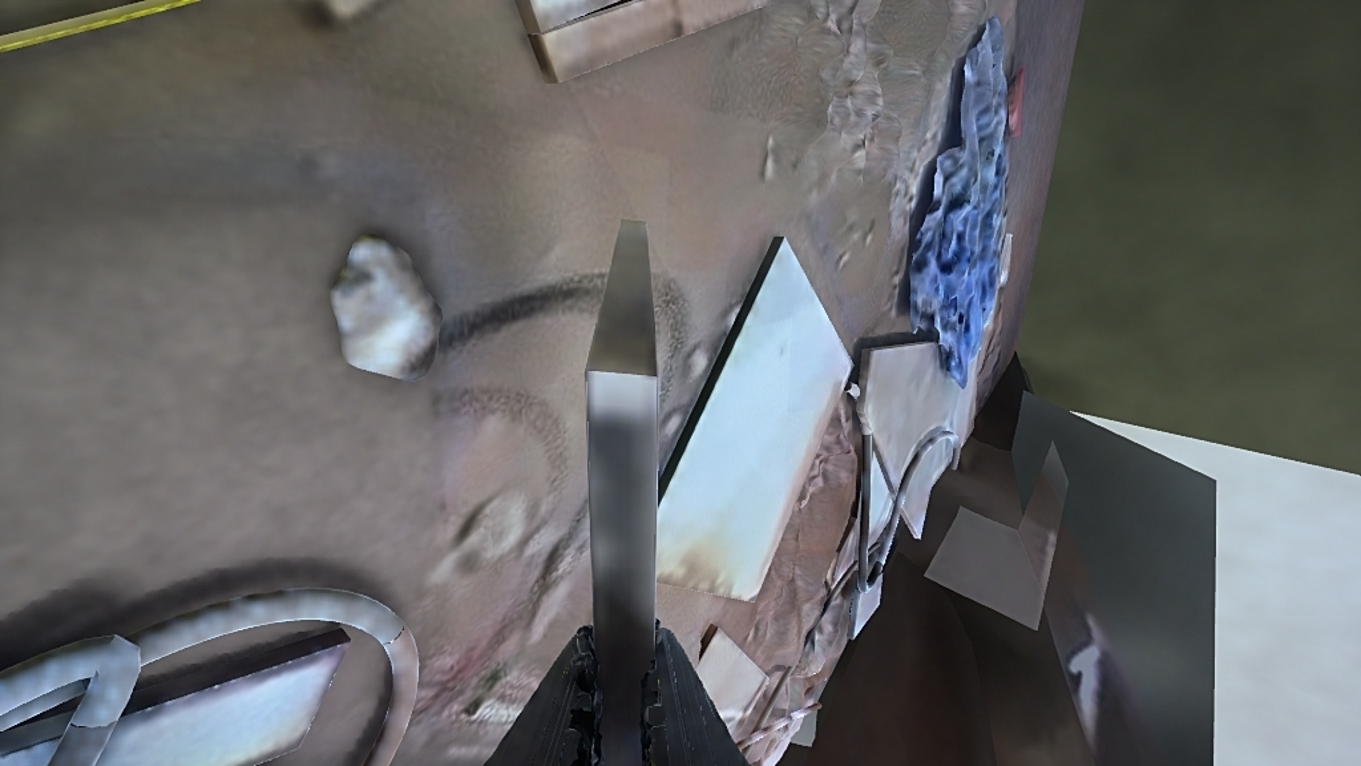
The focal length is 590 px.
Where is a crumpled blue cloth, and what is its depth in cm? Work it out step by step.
Position in the image: (944, 302)
Endpoints: (941, 352), (996, 17)
Apparent size = √((996 − 941)² + (352 − 17)²) = 339 px
Actual size ≈ 34.8 cm
Distance from the camera = focal length × actual size / apparent size = 590 × 34.8 / 339 = 60.6 cm
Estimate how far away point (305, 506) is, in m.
0.181
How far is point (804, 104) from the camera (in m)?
0.349
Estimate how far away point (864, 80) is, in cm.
42.9
